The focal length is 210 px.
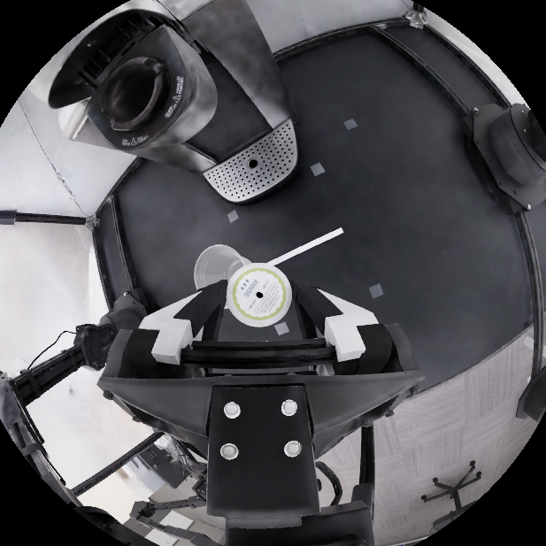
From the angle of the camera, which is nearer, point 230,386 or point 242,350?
point 230,386

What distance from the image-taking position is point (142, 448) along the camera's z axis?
1.235 ft

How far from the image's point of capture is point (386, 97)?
254 millimetres

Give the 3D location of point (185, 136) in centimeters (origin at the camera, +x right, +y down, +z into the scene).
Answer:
(-7.8, -12.2, 15.0)

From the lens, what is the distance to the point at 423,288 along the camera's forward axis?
273 millimetres

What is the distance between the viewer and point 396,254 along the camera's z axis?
0.933ft

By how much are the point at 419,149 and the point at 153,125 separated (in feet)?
1.22

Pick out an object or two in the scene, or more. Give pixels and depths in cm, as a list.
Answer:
- perforated tray (234, 198): 33.1 cm
- white coffee capsule (260, 304): 16.0 cm

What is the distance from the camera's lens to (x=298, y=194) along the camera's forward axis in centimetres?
32.8

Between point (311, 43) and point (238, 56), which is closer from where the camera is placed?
point (238, 56)

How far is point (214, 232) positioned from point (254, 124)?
0.21m

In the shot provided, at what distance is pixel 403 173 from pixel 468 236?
15.1 cm

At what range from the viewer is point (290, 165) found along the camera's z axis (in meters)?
0.29

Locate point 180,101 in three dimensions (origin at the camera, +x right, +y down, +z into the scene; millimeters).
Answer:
(-61, -113, 98)

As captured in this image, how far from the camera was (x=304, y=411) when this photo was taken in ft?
0.17

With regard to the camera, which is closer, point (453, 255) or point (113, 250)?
point (453, 255)

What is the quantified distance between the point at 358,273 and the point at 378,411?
0.26 meters

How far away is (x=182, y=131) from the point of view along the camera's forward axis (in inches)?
5.28
